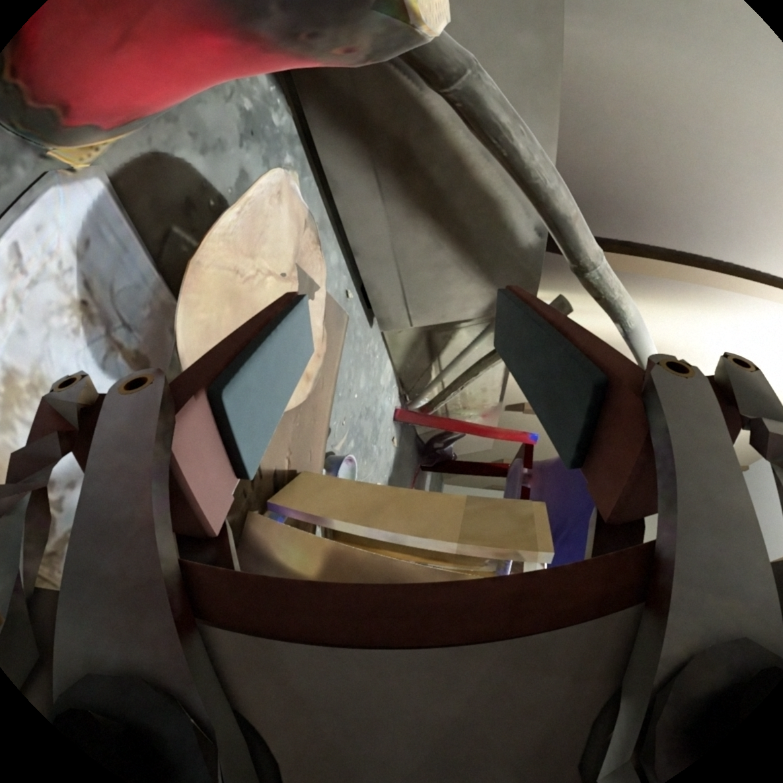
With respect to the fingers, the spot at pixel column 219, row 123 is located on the left.
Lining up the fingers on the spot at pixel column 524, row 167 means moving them fourteen centimetres to the right and nine centimetres up.
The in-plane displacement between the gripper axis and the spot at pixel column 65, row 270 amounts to twenty-one centimetres to the left and two centimetres up.
